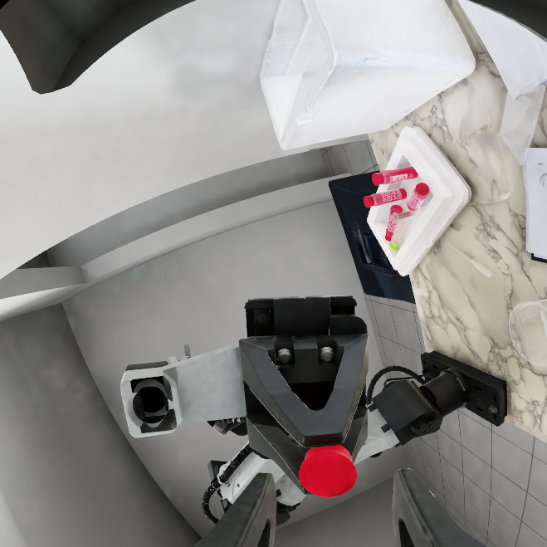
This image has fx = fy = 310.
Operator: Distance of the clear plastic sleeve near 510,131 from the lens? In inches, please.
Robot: 8.6 inches.
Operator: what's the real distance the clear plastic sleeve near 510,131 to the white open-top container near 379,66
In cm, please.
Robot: 14.3 centimetres.
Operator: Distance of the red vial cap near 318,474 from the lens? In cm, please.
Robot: 8.0 centimetres.
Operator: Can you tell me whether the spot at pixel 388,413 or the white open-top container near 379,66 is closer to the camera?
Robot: The white open-top container near 379,66.
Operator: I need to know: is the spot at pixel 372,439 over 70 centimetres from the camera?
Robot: No.
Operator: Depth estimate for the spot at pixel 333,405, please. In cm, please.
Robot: 10.3 centimetres.
